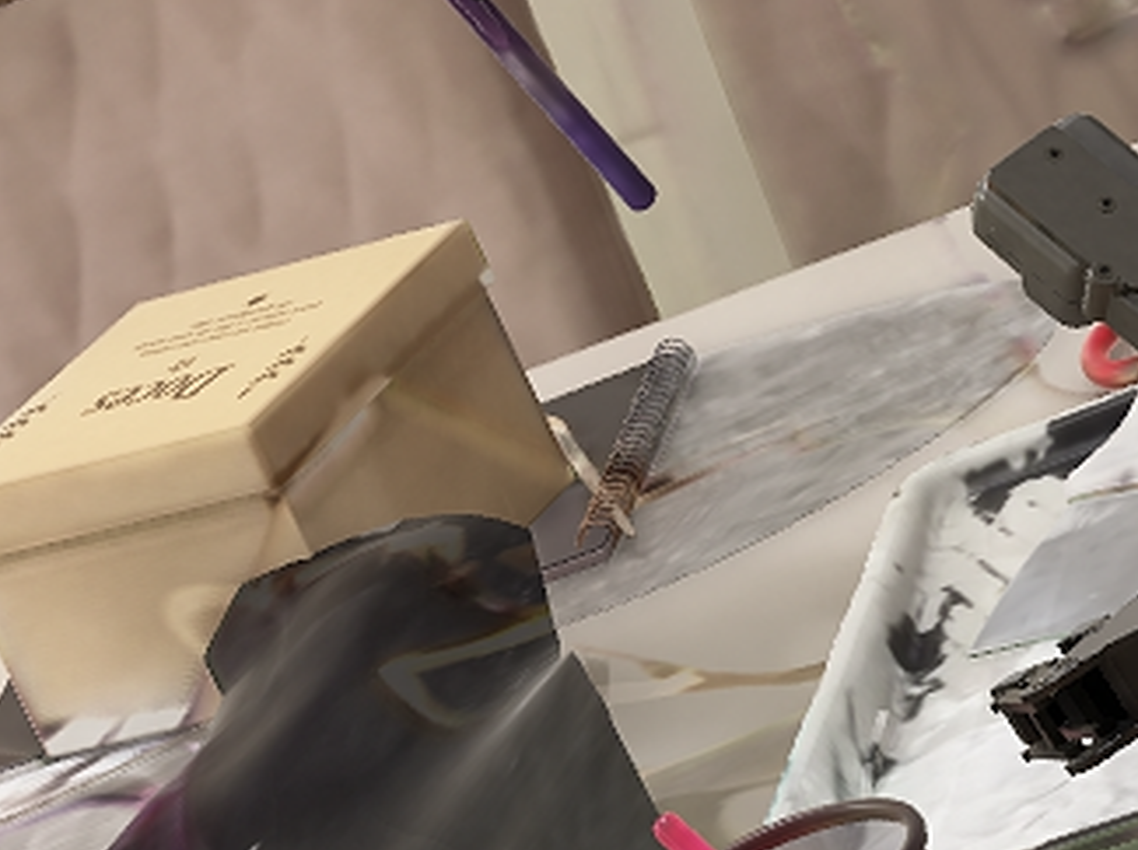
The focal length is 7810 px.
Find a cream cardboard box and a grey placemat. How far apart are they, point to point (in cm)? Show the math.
Cream cardboard box: pixel (89, 606), depth ≈ 290.5 cm
Grey placemat: pixel (922, 376), depth ≈ 296.3 cm
Gap in the image plane ≈ 32.0 cm
Depth gap = 296.3 − 290.5 = 5.8 cm
Total distance = √(gap in the image plane² + depth gap²) = √(32.0² + 5.8²) = 32.5 cm
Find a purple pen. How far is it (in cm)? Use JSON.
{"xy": [544, 96], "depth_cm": 263.5}
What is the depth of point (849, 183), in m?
3.314
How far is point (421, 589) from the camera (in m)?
2.763
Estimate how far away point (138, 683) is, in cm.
291.1
